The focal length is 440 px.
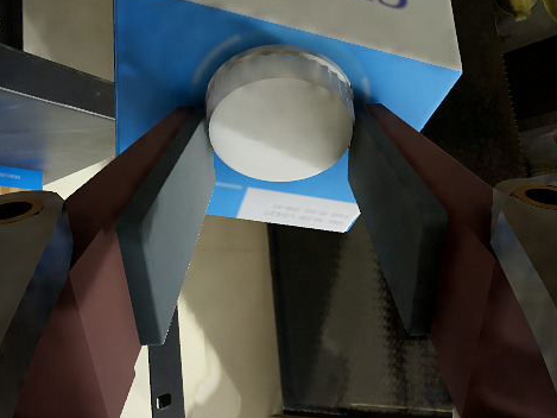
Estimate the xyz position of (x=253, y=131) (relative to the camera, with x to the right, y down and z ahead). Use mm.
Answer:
(-5, -17, 98)

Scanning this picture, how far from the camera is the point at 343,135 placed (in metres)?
0.099

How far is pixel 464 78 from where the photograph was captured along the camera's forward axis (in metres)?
0.677

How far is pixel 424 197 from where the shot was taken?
0.187 ft

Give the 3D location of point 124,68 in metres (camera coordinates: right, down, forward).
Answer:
(-0.033, -0.030, 0.096)

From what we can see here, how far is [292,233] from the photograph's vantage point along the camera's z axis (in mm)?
859

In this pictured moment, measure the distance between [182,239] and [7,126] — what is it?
28.4 cm

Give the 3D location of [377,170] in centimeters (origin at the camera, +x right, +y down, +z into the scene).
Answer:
(1.8, -0.7, 7.8)

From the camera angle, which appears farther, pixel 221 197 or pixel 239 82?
pixel 221 197

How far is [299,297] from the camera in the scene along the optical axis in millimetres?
836

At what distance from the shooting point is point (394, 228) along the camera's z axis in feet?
0.220

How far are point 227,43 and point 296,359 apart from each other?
2.637ft

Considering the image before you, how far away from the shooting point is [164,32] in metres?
0.089

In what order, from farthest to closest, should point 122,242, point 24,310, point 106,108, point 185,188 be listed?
1. point 106,108
2. point 185,188
3. point 122,242
4. point 24,310

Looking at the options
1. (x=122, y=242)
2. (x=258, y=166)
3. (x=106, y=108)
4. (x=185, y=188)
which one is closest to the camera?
(x=122, y=242)

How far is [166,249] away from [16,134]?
0.305m

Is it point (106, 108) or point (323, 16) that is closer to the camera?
point (323, 16)

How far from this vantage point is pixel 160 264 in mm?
61

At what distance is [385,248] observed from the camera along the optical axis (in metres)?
0.074

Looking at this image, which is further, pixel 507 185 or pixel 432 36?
pixel 432 36

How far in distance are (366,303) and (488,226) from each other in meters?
0.732

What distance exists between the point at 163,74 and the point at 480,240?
0.077 meters

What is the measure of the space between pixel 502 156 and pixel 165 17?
0.653 m
